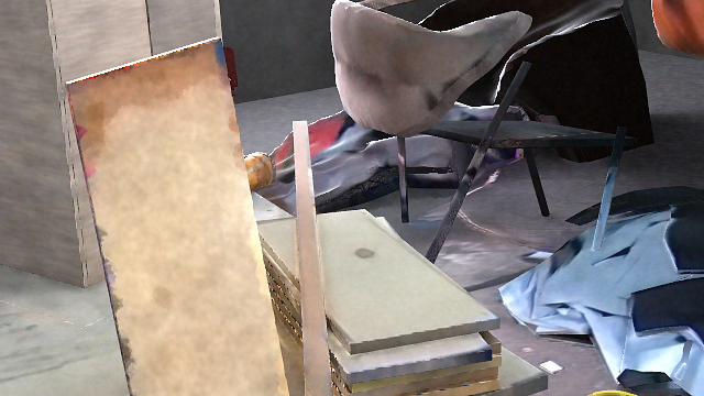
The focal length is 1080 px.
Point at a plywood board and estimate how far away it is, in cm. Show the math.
Pixel: (207, 311)
Opposite edges: (99, 246), (255, 215)
Size in pixels = sqrt((255 - 99)^2 + (246 - 215)^2) = 159 px
Physical size: about 15.6 cm
Distance = focal length * physical size / size in pixels = 1080 * 15.6 / 159 = 106.0 cm
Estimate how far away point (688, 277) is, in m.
2.455
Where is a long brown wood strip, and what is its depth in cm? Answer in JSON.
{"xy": [311, 310], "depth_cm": 116.4}
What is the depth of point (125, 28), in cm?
148.6
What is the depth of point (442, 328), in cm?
113.1
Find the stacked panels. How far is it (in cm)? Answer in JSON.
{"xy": [363, 365], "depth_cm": 108.7}
